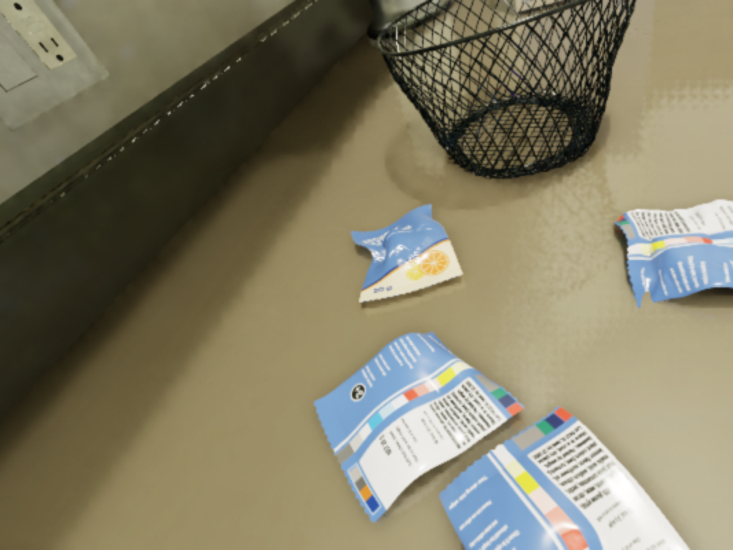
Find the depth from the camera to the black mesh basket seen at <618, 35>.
0.233 meters

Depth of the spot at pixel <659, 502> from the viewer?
0.140 meters

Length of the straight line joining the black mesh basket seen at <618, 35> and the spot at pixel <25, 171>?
0.458 meters

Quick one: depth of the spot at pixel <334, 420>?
0.208 meters

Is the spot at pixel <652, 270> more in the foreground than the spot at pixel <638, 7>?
yes

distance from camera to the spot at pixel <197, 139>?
0.476 meters

